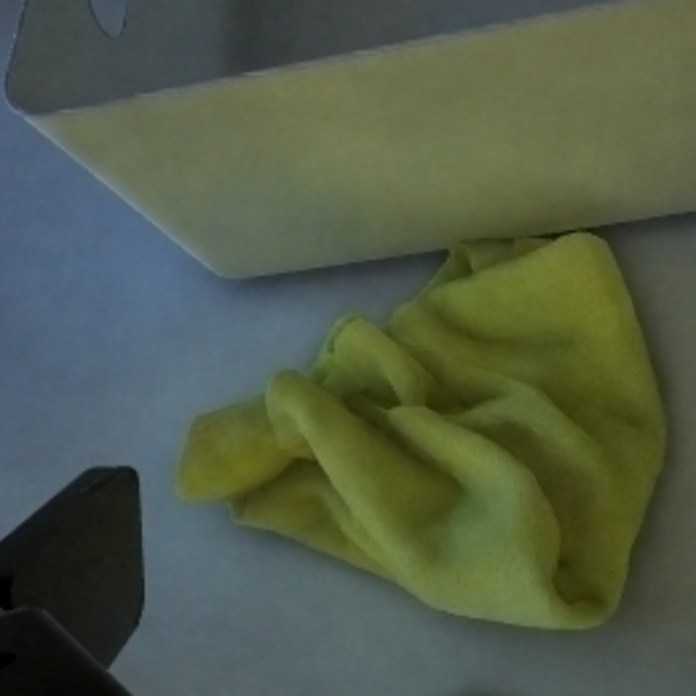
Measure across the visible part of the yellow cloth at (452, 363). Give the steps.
Physical span ~ 16.9 cm
Edge pixels: (383, 578), (494, 238)
Span in the image = sqrt((494 - 383)**2 + (578 - 238)**2) = 358 px
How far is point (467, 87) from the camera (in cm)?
38.1
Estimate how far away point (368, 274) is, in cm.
51.3
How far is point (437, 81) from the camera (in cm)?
37.8
